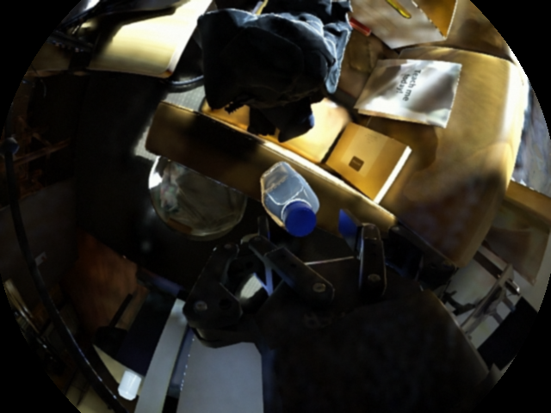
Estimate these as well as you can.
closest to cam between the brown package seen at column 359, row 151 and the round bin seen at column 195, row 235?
brown package
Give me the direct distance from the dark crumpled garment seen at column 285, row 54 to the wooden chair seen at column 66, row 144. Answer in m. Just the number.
1.689
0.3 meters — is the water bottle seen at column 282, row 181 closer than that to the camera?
yes
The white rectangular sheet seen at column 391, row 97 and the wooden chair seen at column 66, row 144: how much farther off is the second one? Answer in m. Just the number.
0.371
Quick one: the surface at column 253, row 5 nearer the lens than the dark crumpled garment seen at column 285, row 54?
no
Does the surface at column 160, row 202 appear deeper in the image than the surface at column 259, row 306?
no
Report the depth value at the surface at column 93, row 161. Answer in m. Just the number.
0.904
